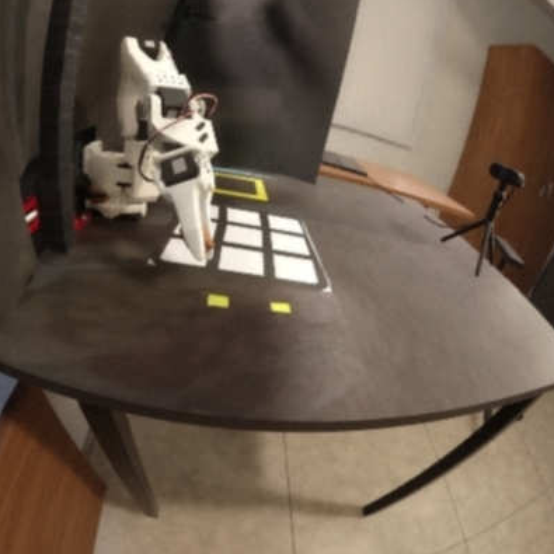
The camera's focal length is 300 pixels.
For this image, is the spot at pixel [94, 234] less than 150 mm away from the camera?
no

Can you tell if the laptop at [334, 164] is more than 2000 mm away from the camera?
no

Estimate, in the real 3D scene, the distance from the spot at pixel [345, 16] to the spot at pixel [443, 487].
approximately 1439 mm

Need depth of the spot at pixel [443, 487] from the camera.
approximately 794 mm

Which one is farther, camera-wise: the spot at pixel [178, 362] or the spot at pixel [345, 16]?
the spot at pixel [345, 16]

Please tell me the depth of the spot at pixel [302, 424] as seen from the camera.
approximately 190 mm

